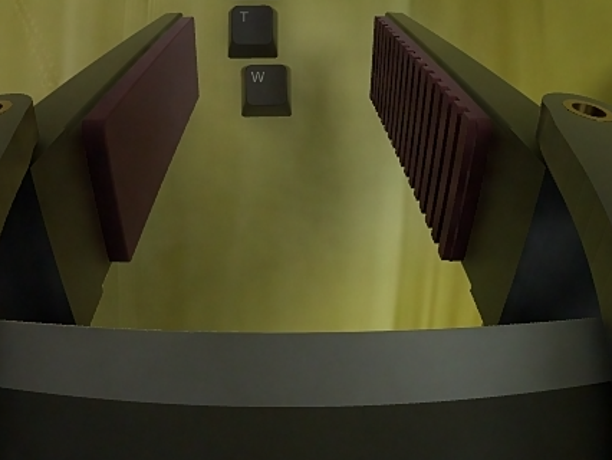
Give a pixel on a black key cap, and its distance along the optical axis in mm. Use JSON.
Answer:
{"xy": [260, 94], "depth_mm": 167}

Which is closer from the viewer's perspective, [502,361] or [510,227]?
[502,361]

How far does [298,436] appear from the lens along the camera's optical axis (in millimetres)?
22

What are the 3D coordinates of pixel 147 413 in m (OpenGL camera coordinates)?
(-0.007, -0.009, -0.022)

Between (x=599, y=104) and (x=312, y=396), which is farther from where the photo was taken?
(x=599, y=104)

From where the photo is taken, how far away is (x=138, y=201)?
2.81 inches

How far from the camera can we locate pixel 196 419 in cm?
2.2

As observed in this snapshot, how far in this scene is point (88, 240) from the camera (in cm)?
5.9

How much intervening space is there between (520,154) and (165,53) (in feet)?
0.21

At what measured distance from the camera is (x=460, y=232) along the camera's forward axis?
6.6cm

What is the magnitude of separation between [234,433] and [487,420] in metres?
0.01

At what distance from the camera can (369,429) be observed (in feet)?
0.07

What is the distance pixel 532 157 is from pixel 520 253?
0.01 m

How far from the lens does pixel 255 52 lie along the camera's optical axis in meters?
0.17

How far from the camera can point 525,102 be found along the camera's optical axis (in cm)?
6.2

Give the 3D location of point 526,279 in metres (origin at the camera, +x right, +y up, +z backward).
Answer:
(0.024, -0.005, -0.052)
